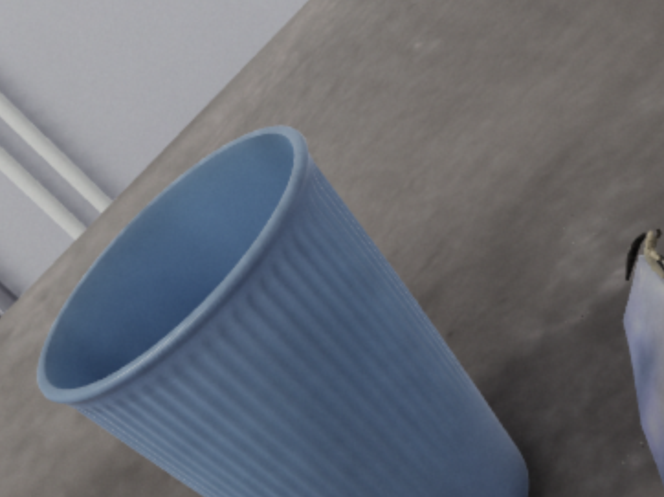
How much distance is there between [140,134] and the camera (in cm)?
141.8

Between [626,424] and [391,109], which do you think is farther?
[391,109]

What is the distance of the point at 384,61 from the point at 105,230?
0.231m

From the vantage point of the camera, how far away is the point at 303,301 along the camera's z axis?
0.231 m

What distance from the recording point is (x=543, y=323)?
330 millimetres

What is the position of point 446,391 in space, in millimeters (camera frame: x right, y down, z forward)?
(26, 33, 261)

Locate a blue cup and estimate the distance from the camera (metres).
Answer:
(362, 395), 0.242 metres

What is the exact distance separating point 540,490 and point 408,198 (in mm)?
185

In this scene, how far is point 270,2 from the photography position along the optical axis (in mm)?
1449

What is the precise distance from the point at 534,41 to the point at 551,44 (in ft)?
0.047

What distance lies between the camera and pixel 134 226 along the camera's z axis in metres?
0.291

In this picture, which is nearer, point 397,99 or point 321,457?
point 321,457

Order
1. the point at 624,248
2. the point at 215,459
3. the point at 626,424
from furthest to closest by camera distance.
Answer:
1. the point at 624,248
2. the point at 626,424
3. the point at 215,459

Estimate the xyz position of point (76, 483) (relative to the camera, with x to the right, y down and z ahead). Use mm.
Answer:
(-108, 99, 467)

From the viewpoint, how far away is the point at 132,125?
55.60 inches

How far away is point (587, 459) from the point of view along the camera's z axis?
279 mm

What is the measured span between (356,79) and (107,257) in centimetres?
32.0

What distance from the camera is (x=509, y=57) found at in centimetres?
47.9
